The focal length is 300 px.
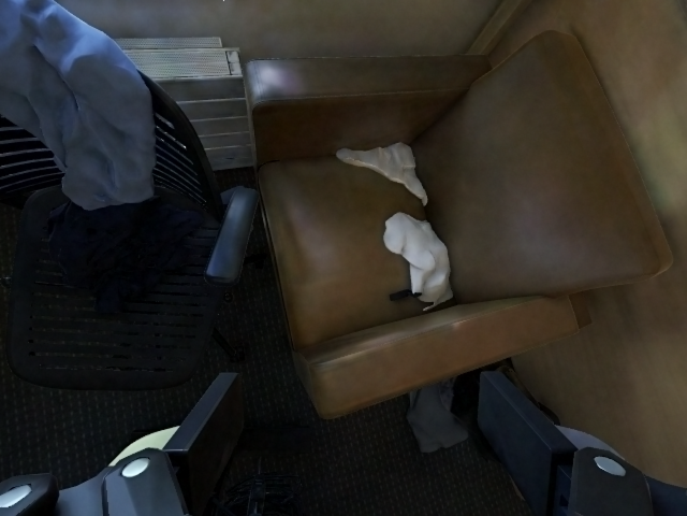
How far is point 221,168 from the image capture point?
112.3 centimetres

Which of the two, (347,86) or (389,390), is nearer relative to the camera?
(389,390)

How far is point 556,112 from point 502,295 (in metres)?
0.439

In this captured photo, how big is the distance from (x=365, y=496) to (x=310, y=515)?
0.709ft

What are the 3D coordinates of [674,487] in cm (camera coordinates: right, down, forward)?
(7.1, 4.9, 6.5)

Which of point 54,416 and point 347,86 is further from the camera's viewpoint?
point 54,416

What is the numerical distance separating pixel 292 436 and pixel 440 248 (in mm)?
839

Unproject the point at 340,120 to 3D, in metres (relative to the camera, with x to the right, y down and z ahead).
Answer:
(-0.007, -0.353, 0.779)

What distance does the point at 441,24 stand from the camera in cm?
90.4

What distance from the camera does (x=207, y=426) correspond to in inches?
3.16

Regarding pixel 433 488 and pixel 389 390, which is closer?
pixel 389 390

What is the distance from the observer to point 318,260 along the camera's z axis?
33.69 inches

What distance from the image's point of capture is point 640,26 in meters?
0.611

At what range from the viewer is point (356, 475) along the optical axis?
3.874 ft

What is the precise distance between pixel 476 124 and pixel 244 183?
93.3 cm

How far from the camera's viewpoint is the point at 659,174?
0.632 meters

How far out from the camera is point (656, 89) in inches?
23.96
